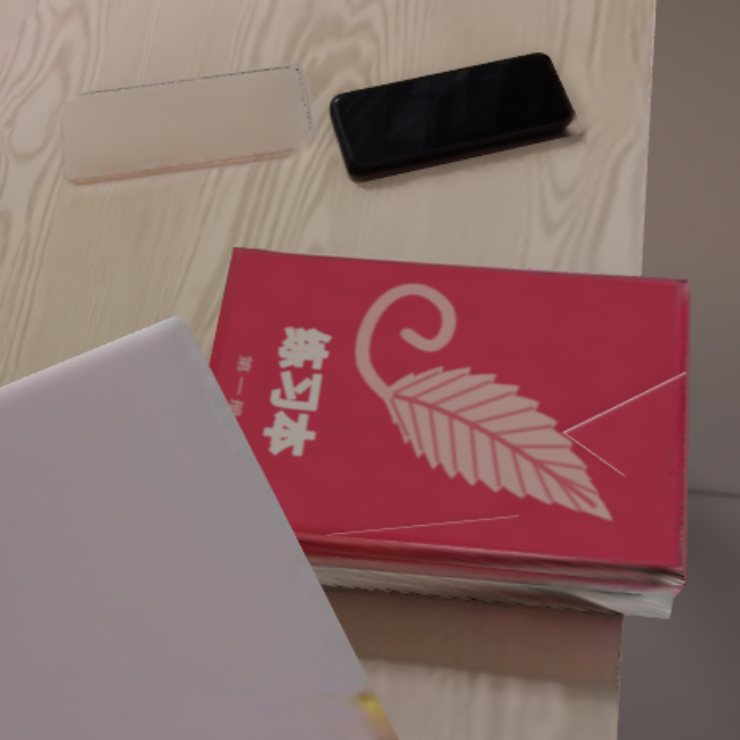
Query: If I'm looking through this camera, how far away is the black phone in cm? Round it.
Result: That's 120 cm.
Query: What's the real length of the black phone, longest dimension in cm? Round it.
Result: Probably 17 cm.
